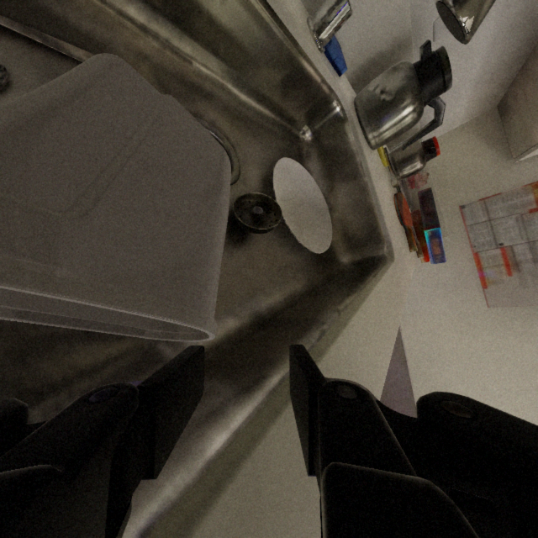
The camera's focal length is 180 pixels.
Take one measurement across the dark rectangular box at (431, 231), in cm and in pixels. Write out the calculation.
Actual span ~ 44.1 cm
Opposite edges: (424, 189), (438, 263)
Span in the image = sqrt((438 - 424)**2 + (263 - 189)**2) = 75 px
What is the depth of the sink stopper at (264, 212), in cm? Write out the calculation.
Actual span ~ 7.9 cm
Opposite edges: (233, 212), (282, 212)
Span in the image = 282 - 233 = 49 px
Distance = focal length * actual span / span in the image = 180 * 7.9 / 49 = 29.0 cm
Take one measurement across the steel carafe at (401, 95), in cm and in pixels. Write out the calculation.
Actual span ~ 20.7 cm
Opposite edges: (384, 72), (428, 132)
Span in the image = sqrt((428 - 384)**2 + (132 - 72)**2) = 74 px
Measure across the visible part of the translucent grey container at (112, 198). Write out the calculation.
Actual span ~ 22.4 cm
Opposite edges: (106, 332), (119, 57)
Span in the image = sqrt((119 - 106)**2 + (332 - 57)**2) = 275 px
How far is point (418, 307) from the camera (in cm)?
142.7
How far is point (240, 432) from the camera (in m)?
0.095
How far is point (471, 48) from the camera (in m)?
0.575
